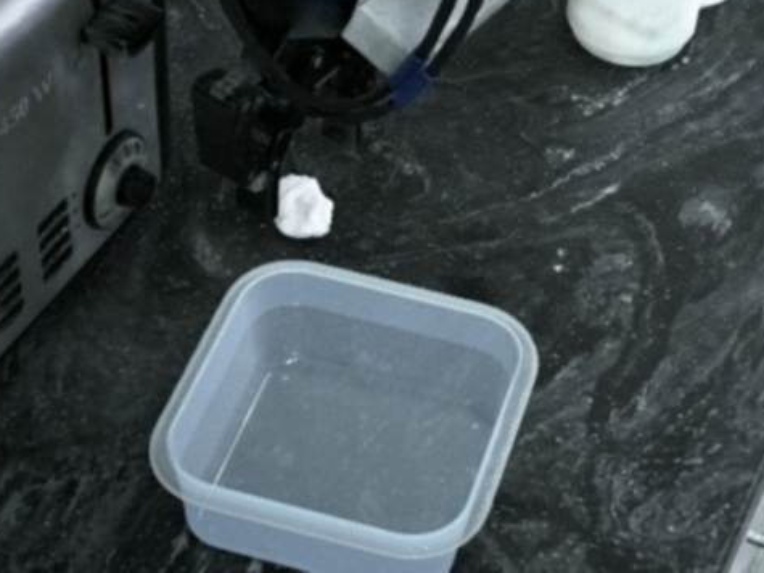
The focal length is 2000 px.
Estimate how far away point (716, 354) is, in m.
1.002
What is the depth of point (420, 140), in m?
1.101
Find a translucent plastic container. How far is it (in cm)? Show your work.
Position in the image: (328, 401)
Endpoints: (178, 379), (504, 466)
Size in the image = √((504 - 178)² + (466 - 379)²) = 337 px
Actual size ≈ 15.0 cm
Depth = focal length × actual size / size in the image = 2000 × 15.0 / 337 = 89.0 cm
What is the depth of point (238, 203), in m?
1.008
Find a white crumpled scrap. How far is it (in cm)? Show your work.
Position in the image: (308, 208)
Endpoints: (299, 238), (309, 178)
Size in the image = √((309 - 299)² + (238 - 178)²) = 61 px
Actual size ≈ 3.2 cm
Depth = focal length × actual size / size in the image = 2000 × 3.2 / 61 = 104.9 cm
